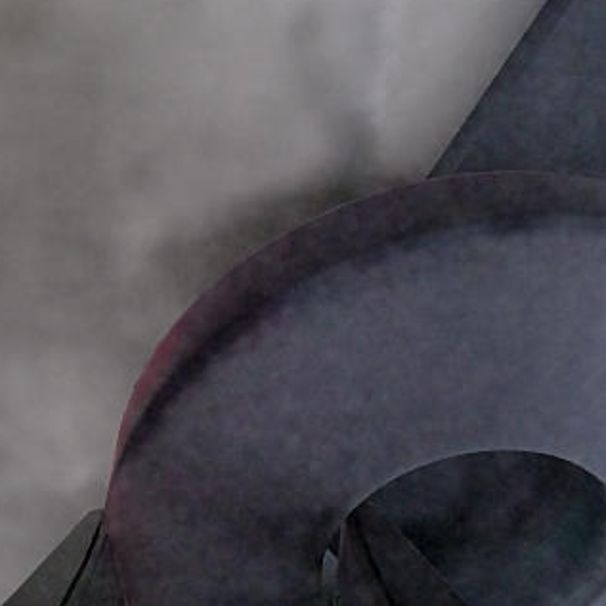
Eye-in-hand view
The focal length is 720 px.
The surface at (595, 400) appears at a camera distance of 8.3 cm.
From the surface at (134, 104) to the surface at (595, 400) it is 6.9 cm.
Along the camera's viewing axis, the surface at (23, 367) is 11.8 cm out.
